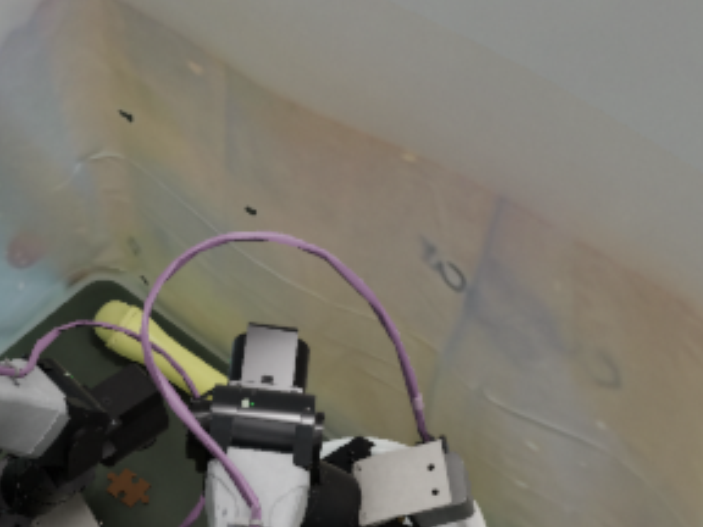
So how far away from us is pixel (25, 498) in this picture? -> 121.6cm
Let me know the depth of pixel (142, 433). -> 122.4cm
I want to know how far pixel (20, 401) is from the camera. -> 105.2cm
Which is nearer in depth, pixel (233, 459) or pixel (347, 484)? -> pixel (233, 459)
